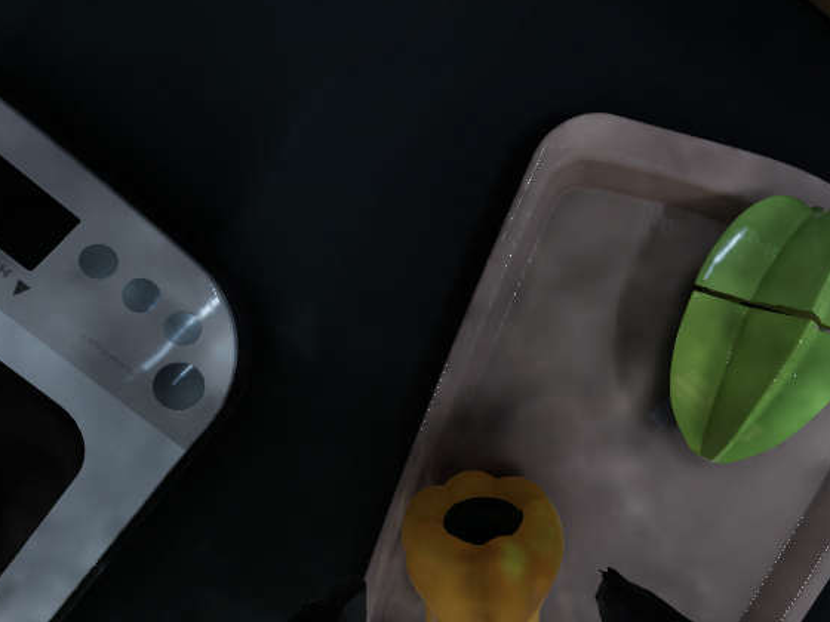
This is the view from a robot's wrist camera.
Which way should the end effector shift to line up with the green toy vegetable at (737, 342), left or right?
=> right
Which way should the end effector shift to line up with the spot at pixel (775, 39), left or right?
=> right
Which way should the end effector shift to line up with the spot at pixel (110, 532), left or right?
=> left
Am I supposed to move up or down in my camera frame to point at the green toy vegetable at (737, 342)?
=> up
